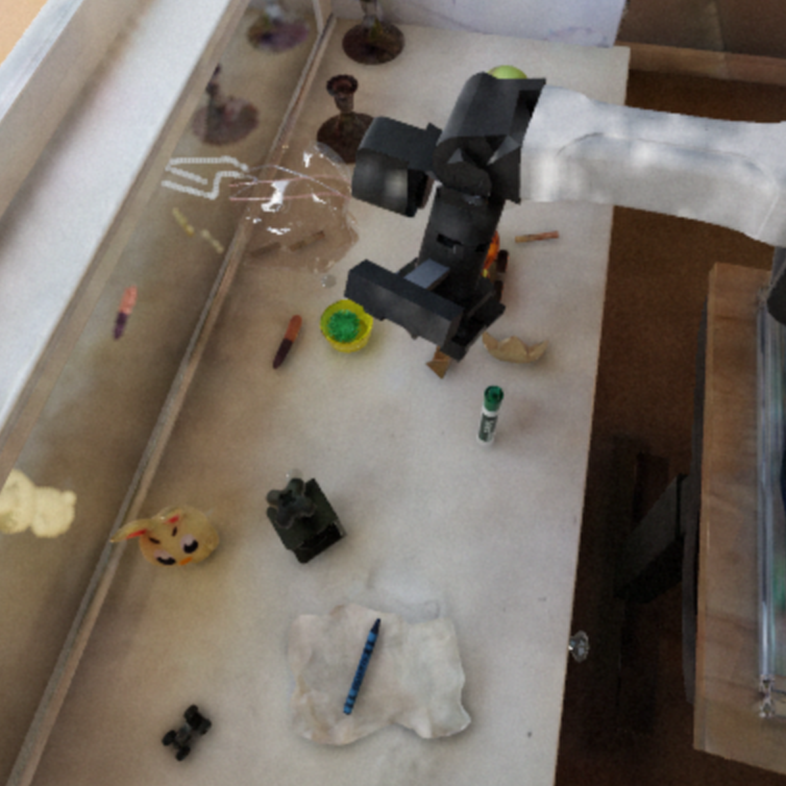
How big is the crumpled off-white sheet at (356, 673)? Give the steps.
Physical size ≈ 14.7 cm
Opposite edges: (294, 678), (460, 665)
Size in the image = √((460 − 294)² + (678 − 665)²) = 167 px
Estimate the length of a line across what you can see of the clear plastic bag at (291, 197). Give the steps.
Physical size ≈ 16.5 cm
Opposite edges: (284, 142), (302, 272)
Size in the image = √((302 − 284)² + (272 − 142)²) = 131 px
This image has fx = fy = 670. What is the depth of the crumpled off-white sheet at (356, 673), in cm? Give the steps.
Depth = focal length × physical size / size in the image = 670 × 14.7 / 167 = 59.0 cm
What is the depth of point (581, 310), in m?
0.787
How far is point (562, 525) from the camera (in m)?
0.673
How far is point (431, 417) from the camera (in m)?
0.732
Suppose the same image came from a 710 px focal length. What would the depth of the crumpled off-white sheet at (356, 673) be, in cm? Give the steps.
Depth = focal length × physical size / size in the image = 710 × 14.7 / 167 = 62.5 cm
